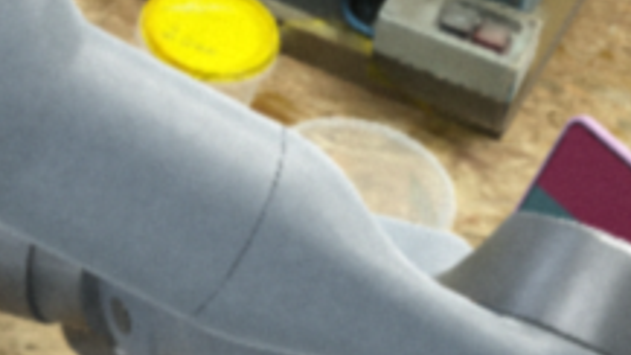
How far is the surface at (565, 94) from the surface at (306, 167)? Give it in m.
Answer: 0.8 m
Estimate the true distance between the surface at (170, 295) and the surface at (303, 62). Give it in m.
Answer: 0.8 m
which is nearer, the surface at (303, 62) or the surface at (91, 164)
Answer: The surface at (91, 164)
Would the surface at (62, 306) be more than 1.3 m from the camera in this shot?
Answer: Yes
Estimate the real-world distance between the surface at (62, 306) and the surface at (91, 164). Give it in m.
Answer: 0.4 m
